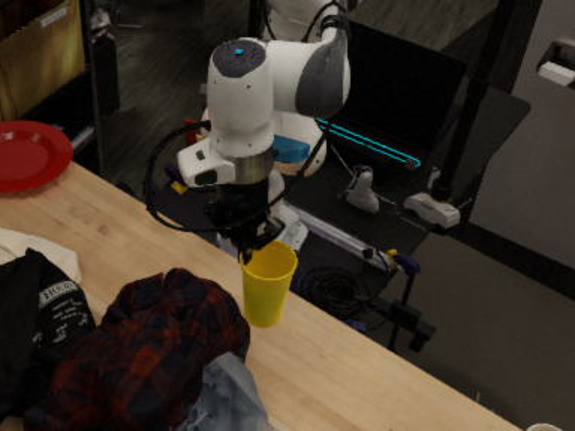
Q: Depth to the dark red plaid shirt seen at column 135, row 379, please. Use a full sentence.
A: The dark red plaid shirt seen at column 135, row 379 is at a depth of 1.22 metres.
Q: Estimate the distance from the camera to point column 153, row 190. Use a full sentence.
A: The distance between the camera and point column 153, row 190 comes out to 2.06 metres.
Q: Looking at this photo, what's the depth of point column 279, row 310? Use a full sentence.
A: In camera coordinates, point column 279, row 310 has a depth of 1.26 metres.
Q: distance the dark red plaid shirt seen at column 135, row 379 and the yellow cup seen at column 271, row 300
Reply in plain English.
A: Straight-line distance, the dark red plaid shirt seen at column 135, row 379 to the yellow cup seen at column 271, row 300: 0.24 metres.
